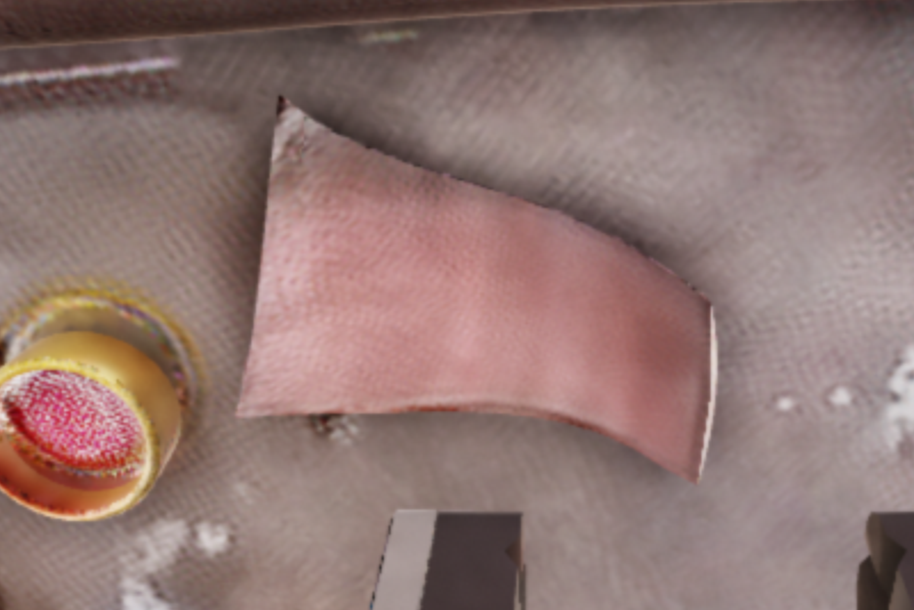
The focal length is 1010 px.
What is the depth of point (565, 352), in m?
0.177
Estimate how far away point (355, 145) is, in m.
0.163
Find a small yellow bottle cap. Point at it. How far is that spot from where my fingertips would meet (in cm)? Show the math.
Where the fingertips would meet: pixel (692, 543), depth ≈ 12.1 cm
Small yellow bottle cap: pixel (53, 423), depth ≈ 18.3 cm
Forward = object depth - fingertip depth = 18.3 - 12.1 = 6.2 cm
Right of the fingertips ≈ -10.9 cm
Down from the fingertips ≈ -0.3 cm
Total distance = √(forward² + right² + down²) = √(6.2² + (-10.9)² + (-0.3)²) = 12.5 cm
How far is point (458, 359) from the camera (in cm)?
17.9
